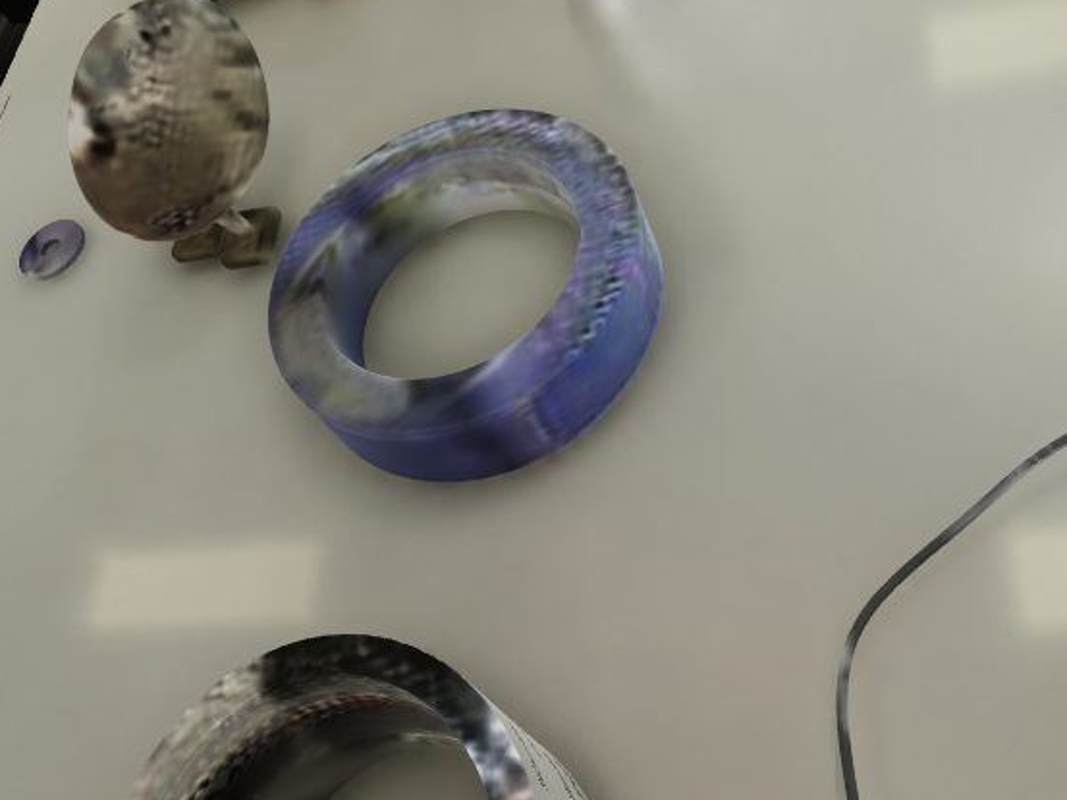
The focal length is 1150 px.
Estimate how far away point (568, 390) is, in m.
0.283
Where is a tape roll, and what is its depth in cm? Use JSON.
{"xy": [292, 704], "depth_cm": 23.3}
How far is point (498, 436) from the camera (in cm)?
28.5
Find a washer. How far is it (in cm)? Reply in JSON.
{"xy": [27, 259], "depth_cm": 41.1}
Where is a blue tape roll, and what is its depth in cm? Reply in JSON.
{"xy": [467, 166], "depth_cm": 33.5}
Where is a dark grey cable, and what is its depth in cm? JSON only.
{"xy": [876, 600], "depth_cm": 24.4}
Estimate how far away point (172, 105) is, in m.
0.319
